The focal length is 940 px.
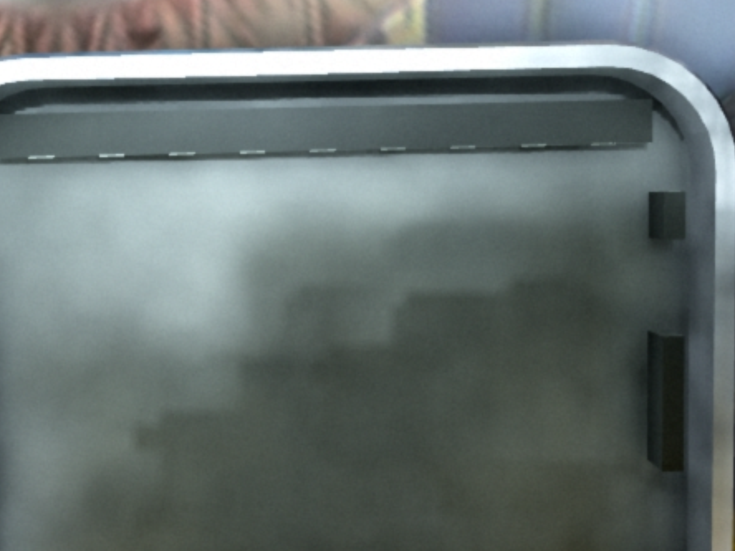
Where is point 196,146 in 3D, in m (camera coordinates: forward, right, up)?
(0.086, -0.016, 0.012)

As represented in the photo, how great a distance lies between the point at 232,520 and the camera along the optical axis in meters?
0.09

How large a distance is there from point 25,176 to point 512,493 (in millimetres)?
56

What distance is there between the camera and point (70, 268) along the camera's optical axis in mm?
89

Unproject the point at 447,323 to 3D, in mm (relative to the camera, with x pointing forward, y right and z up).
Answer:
(91, 8, -5)

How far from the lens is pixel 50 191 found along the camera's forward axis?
3.46 inches

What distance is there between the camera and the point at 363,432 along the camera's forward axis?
0.300 feet

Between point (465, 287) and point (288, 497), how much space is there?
2.7 cm

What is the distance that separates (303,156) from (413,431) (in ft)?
0.09

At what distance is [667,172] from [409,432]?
35 mm

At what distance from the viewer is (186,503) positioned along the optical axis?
0.299ft

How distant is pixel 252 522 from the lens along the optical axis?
0.301 ft

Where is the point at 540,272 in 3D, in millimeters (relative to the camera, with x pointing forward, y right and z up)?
(91, 17, 0)

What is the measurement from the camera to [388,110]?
0.09m

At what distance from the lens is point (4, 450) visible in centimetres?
9.0

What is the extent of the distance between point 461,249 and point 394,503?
26mm

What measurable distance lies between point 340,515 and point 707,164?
4.8 centimetres

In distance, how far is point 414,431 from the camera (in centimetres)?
9.2
